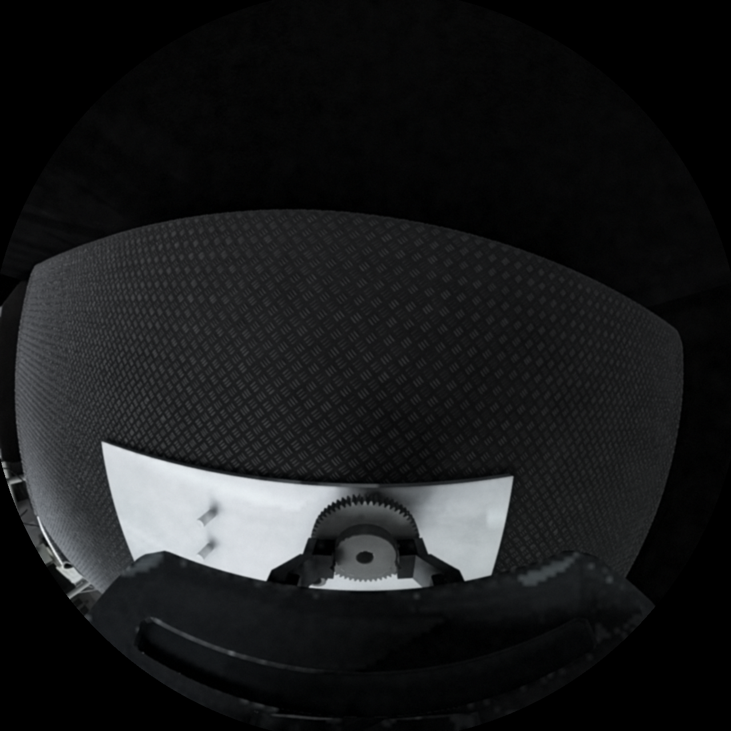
Q: Camera distance of the large grey gear at column 361, row 525 (meters)?
A: ~0.122 metres
Q: Give me the depth of the surface at column 614, row 484. Answer in meters.
A: ~0.160 metres
Q: Depth reading at the surface at column 361, row 426 (meters)?
A: ~0.167 metres
Q: What's the 3D distance the large grey gear at column 361, row 525 to the surface at column 361, row 426 (meters)?
A: ~0.065 metres
